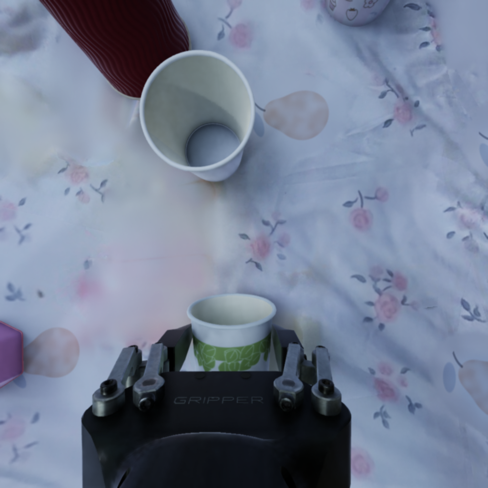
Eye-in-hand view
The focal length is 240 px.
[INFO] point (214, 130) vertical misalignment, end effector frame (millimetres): up by 169
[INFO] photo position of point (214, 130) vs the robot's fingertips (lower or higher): higher
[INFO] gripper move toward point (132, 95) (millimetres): left by 93 / up by 203 / forward by 22
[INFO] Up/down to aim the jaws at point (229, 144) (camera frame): up
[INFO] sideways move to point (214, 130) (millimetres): left by 17
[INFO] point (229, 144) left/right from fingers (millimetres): left by 4
